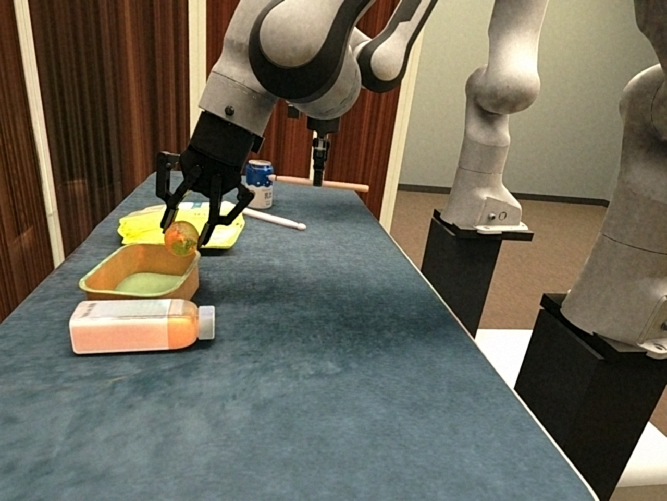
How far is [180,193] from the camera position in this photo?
1.838 feet

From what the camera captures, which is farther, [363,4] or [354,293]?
[354,293]

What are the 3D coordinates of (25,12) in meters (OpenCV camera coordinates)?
(-0.800, -0.618, 1.103)

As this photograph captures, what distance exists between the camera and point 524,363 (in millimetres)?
766

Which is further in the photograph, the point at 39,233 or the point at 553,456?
the point at 39,233

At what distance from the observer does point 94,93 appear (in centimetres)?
130.9

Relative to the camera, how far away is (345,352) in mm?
549

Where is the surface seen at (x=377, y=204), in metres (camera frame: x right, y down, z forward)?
(0.228, -0.242, 2.230)

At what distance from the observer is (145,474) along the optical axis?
356 mm

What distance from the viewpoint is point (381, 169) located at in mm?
2157

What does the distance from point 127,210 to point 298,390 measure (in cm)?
69.2

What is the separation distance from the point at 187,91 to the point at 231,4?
34.6 cm

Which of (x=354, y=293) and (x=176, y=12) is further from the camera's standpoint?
(x=176, y=12)

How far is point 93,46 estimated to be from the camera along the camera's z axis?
1.267 metres

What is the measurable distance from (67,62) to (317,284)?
107.7cm

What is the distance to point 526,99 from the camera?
0.899 m

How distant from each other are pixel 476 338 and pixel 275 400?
0.982m
